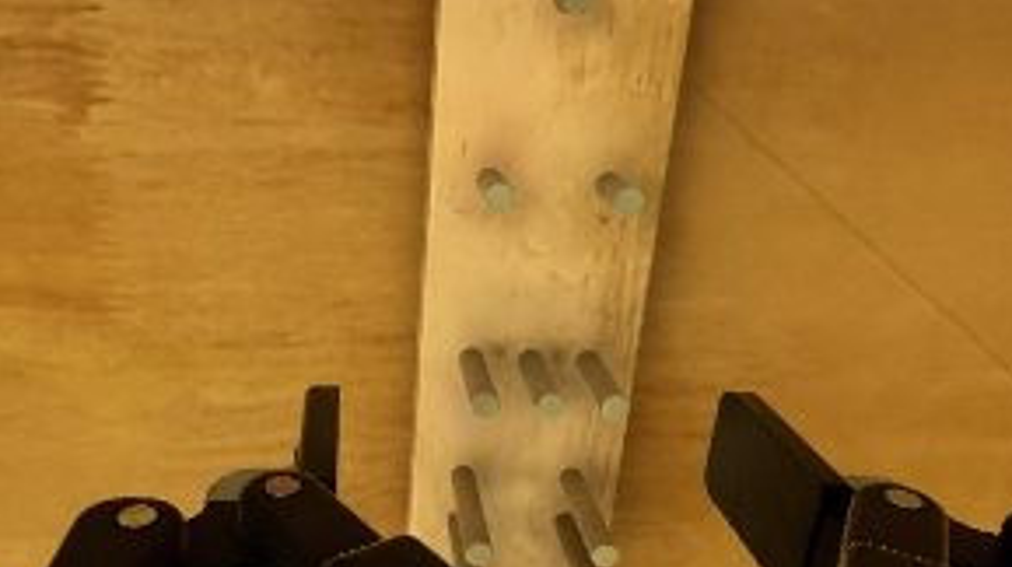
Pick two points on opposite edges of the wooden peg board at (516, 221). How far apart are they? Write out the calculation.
True size ≈ 5.3 cm
Opposite edges: (424, 209), (654, 241)
Apparent size = √((654 − 424)² + (241 − 209)²) = 232 px
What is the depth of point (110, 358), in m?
0.216
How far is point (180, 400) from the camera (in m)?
0.221
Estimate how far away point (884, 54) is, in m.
0.194
